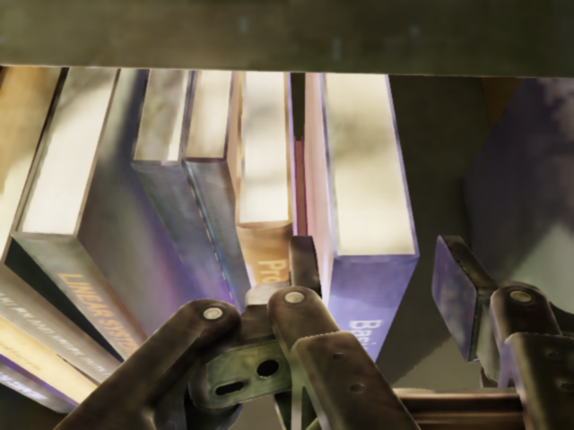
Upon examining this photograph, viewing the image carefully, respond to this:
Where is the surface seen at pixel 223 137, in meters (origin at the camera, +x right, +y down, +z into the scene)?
(-0.023, -0.028, 0.200)

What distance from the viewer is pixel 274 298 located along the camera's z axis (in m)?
0.12

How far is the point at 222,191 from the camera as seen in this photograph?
0.21m

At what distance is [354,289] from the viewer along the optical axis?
0.560 feet

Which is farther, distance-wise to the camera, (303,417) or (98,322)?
(98,322)

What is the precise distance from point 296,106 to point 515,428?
428mm

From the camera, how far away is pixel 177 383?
0.10 meters

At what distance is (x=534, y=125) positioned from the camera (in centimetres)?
32.5

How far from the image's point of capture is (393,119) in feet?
0.60

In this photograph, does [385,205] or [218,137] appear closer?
[385,205]

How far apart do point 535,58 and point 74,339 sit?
0.22 m

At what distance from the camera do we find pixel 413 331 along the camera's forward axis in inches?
15.26

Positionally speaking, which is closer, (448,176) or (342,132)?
(342,132)

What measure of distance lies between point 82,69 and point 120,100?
0.02m

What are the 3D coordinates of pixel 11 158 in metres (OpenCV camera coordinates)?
(-0.093, -0.019, 0.185)

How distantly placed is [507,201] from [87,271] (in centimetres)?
27.8

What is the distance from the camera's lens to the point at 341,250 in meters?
0.16

